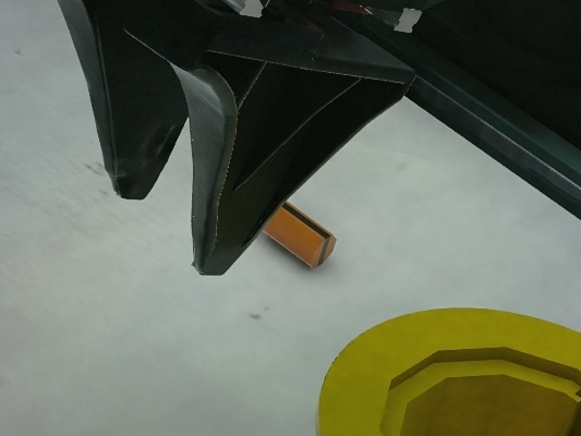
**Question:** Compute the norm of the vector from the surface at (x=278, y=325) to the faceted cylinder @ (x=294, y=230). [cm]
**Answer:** The 3D distance between the surface at (x=278, y=325) and the faceted cylinder @ (x=294, y=230) comes to 4.0 cm.

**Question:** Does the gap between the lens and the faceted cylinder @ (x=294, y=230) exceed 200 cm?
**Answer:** No.

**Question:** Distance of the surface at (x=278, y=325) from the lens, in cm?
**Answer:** Measured from the camera, the surface at (x=278, y=325) is 86.1 cm away.

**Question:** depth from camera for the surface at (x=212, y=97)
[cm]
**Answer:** The camera is separated from the surface at (x=212, y=97) by 63.6 cm.

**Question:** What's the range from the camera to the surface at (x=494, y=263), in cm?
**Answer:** Relative to the camera, the surface at (x=494, y=263) sits at a depth of 91.5 cm.

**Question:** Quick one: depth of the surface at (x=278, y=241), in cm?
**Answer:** Relative to the camera, the surface at (x=278, y=241) sits at a depth of 89.0 cm.

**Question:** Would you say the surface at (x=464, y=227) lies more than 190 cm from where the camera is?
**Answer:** No.

